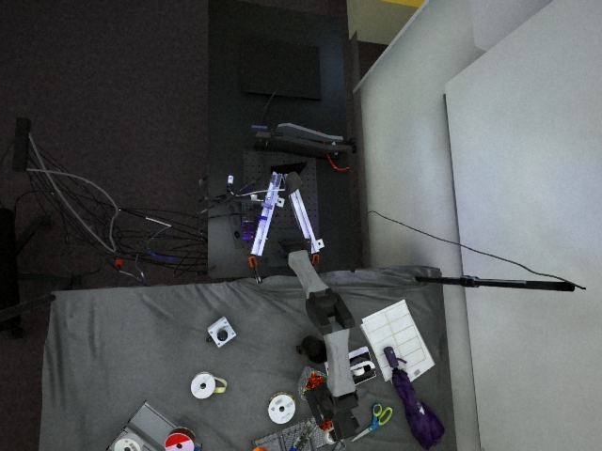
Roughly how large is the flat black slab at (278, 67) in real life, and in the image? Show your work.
Actual size ~ 34.3 cm
Edge pixels: (241, 64), (320, 72)
Size in the image = sqrt((320 - 241)**2 + (72 - 64)**2) = 79 px
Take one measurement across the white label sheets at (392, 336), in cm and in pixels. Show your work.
Actual size ~ 26.9 cm
Edge pixels: (382, 309), (406, 370)
Size in the image = sqrt((406 - 382)**2 + (370 - 309)**2) = 66 px
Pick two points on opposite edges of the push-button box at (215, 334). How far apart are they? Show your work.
Actual size ~ 10.3 cm
Edge pixels: (206, 341), (230, 325)
Size in the image = sqrt((230 - 206)**2 + (341 - 325)**2) = 29 px
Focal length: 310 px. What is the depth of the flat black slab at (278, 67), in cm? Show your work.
Depth = focal length * actual size / size in the image = 310 * 34.3 / 79 = 134.6 cm
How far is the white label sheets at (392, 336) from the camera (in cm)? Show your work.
Depth = focal length * actual size / size in the image = 310 * 26.9 / 66 = 126.3 cm
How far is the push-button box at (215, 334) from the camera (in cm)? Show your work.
Depth = focal length * actual size / size in the image = 310 * 10.3 / 29 = 110.1 cm
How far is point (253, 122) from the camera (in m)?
1.268
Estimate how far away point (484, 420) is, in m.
1.159
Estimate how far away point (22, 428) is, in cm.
153.9
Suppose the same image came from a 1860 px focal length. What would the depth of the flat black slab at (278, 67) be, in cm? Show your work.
Depth = focal length * actual size / size in the image = 1860 * 34.3 / 79 = 807.6 cm
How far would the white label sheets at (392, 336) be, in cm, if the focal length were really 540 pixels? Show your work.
Depth = focal length * actual size / size in the image = 540 * 26.9 / 66 = 220.1 cm
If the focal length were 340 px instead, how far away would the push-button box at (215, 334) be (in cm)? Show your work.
Depth = focal length * actual size / size in the image = 340 * 10.3 / 29 = 120.8 cm
